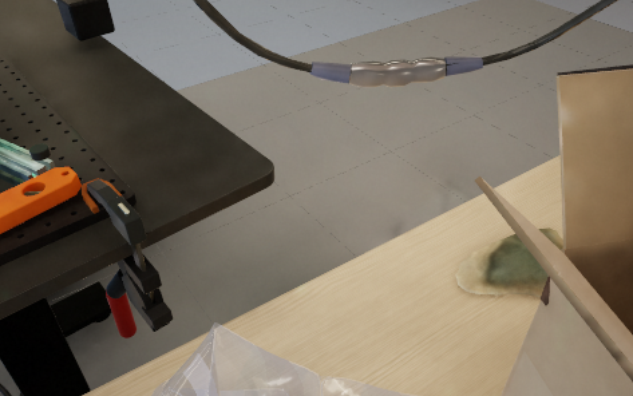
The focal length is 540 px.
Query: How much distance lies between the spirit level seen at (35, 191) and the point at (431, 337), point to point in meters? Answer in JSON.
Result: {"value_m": 0.43}
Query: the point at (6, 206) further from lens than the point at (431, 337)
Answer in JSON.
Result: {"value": false}
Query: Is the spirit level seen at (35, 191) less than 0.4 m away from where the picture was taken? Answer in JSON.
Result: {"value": false}
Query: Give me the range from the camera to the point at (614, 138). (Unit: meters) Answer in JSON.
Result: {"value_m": 0.31}
